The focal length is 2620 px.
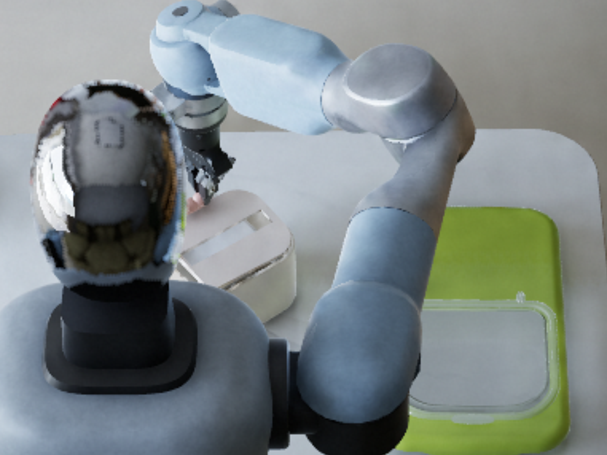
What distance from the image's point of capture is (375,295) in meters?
2.413

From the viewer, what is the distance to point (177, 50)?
2852 mm

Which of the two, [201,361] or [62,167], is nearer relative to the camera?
[62,167]

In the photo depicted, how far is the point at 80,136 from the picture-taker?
216.6 cm

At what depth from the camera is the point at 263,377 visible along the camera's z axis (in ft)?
7.742

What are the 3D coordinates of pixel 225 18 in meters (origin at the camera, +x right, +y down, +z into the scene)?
(-0.084, -0.227, 2.836)

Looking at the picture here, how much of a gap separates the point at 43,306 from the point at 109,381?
0.116 meters

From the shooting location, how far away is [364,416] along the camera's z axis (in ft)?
7.755

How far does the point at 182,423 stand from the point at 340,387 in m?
0.152

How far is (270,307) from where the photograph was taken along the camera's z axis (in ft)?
10.399

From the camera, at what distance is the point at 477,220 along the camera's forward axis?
3249 millimetres

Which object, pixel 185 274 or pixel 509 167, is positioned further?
pixel 509 167

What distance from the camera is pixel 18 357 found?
234.8 centimetres

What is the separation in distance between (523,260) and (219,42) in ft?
1.957

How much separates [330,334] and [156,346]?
0.572 feet

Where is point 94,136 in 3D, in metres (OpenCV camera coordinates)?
(-0.172, -0.076, 2.164)

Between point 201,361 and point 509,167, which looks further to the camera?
point 509,167
